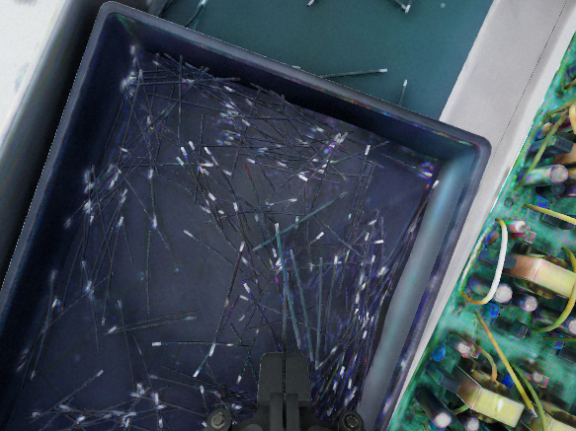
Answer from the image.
Input: What's the camera depth reading for the dark tray near 94,121? I need it in cm. Roughly is fine. Leave out the unit.
Output: 12
Input: What's the camera depth reading for the surface at 297,397? I need it in cm. Roughly is fine. Leave out the unit.
Output: 9
Input: What's the camera depth reading for the surface at 61,236? I need it in cm. Roughly is fine. Leave out the unit.
Output: 13
Input: What's the camera depth reading for the surface at 85,217? I need it in cm. Roughly is fine. Leave out the unit.
Output: 13
